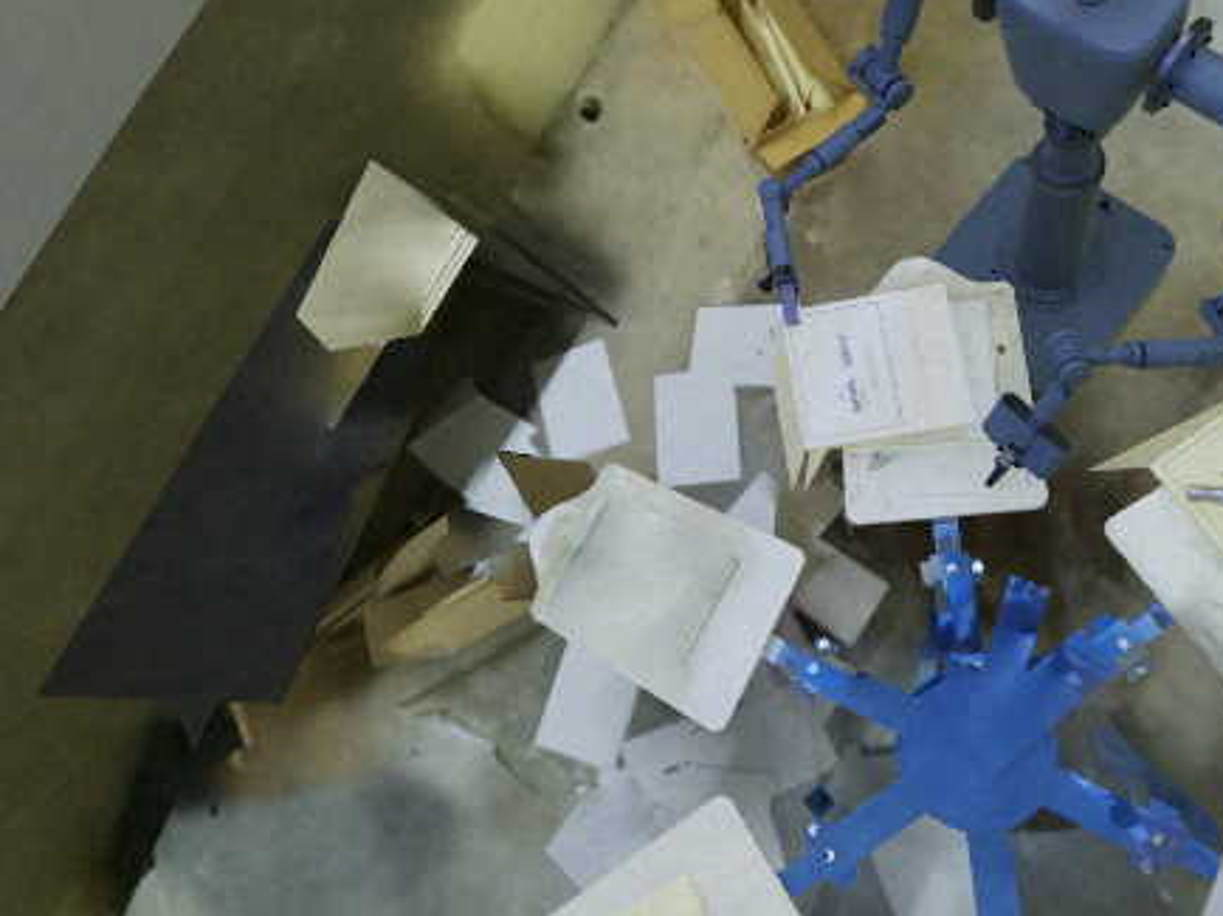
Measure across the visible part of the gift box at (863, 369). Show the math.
Physical size: about 29.5 cm
Opposite edges: (848, 301), (880, 439)
Size in pixels = sqrt((880 - 848)^2 + (439 - 301)^2) = 142 px
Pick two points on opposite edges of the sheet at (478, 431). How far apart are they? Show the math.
Physical size: about 28.9 cm
Opposite edges: (438, 473), (501, 407)
Size in pixels = sqrt((501 - 438)^2 + (473 - 407)^2) = 91 px
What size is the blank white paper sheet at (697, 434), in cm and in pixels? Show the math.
Physical size: about 31.8 cm
Opposite edges: (695, 381), (699, 481)
Size in pixels = sqrt((699 - 695)^2 + (481 - 381)^2) = 100 px
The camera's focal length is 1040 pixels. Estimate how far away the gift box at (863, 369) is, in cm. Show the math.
Distance = focal length * physical size / size in pixels = 1040 * 29.5 / 142 = 216.1 cm
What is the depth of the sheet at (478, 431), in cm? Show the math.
Distance = focal length * physical size / size in pixels = 1040 * 28.9 / 91 = 330.3 cm
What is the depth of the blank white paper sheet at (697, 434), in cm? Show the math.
Distance = focal length * physical size / size in pixels = 1040 * 31.8 / 100 = 330.7 cm
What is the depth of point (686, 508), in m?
2.14
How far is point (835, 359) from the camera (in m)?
2.08
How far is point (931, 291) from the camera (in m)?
2.08
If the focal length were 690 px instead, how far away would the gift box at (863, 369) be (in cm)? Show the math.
Distance = focal length * physical size / size in pixels = 690 * 29.5 / 142 = 143.3 cm
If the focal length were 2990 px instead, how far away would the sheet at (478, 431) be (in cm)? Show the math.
Distance = focal length * physical size / size in pixels = 2990 * 28.9 / 91 = 949.6 cm
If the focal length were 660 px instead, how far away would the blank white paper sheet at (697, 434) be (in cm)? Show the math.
Distance = focal length * physical size / size in pixels = 660 * 31.8 / 100 = 209.9 cm
